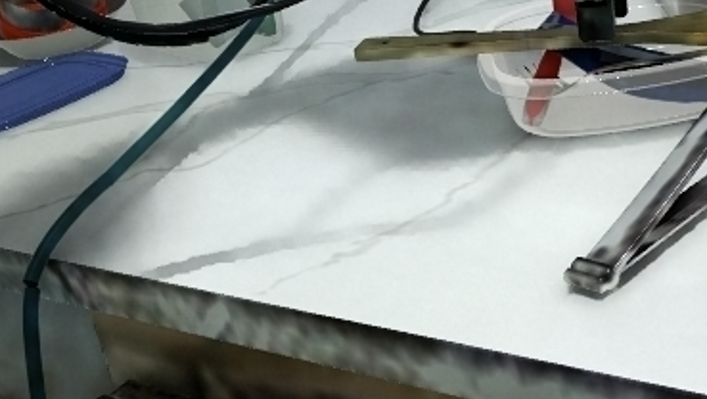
From where the picture was taken, the blue plastic lid at pixel (45, 94) is about 97.7 cm away.
The segment joining the point at (71, 229) and the blue plastic lid at pixel (45, 94) has a length of 26.9 cm.
The wooden spatula at pixel (663, 29) sits 70.7 cm from the camera.
In terms of distance to the camera, between the point at (46, 215) and the point at (596, 271) the larger belongs to the point at (46, 215).
The point at (171, 169) has a depth from the camera of 79.7 cm.
